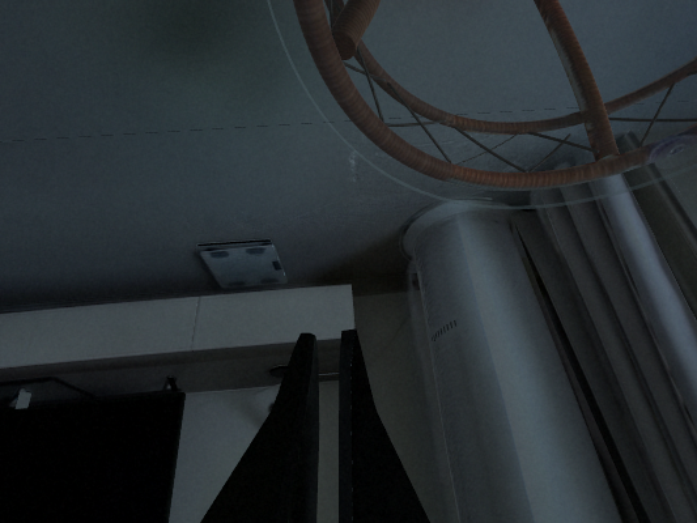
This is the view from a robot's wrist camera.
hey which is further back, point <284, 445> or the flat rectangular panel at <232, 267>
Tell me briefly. I think the flat rectangular panel at <232, 267>.
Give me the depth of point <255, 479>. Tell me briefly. Approximately 91 millimetres.
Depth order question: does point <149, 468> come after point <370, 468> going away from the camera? Yes
